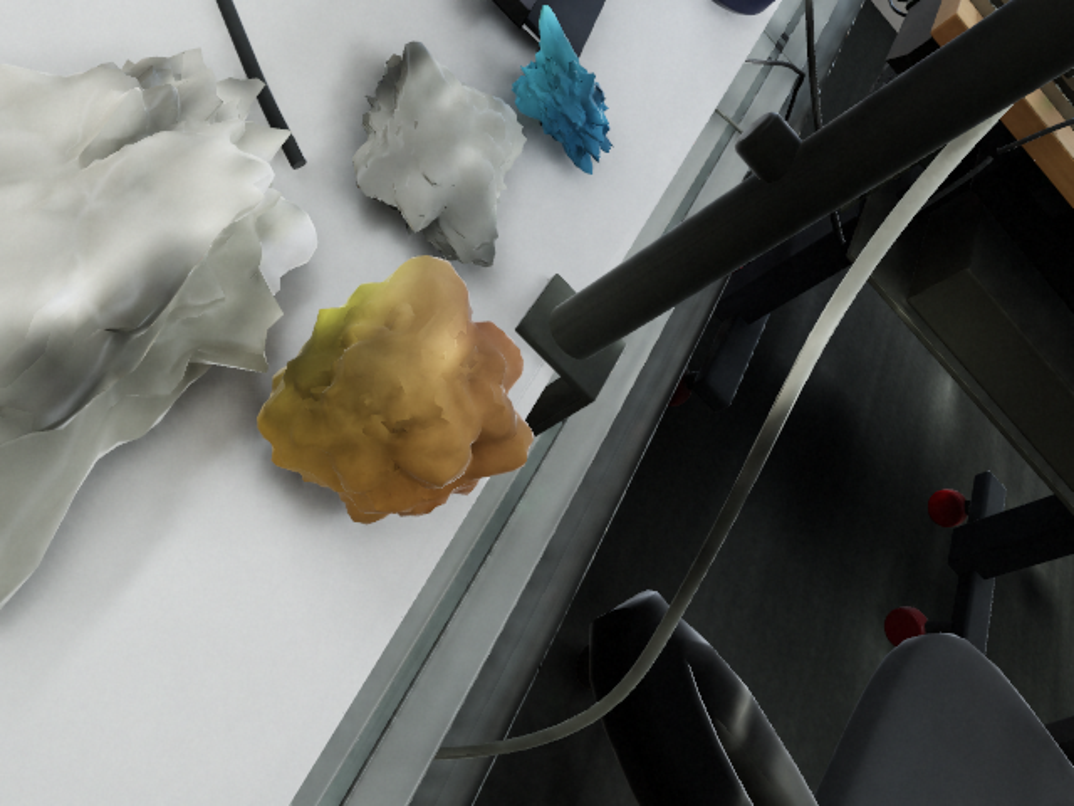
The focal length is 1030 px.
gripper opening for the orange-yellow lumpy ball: 7.9cm
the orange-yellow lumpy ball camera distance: 27.9cm
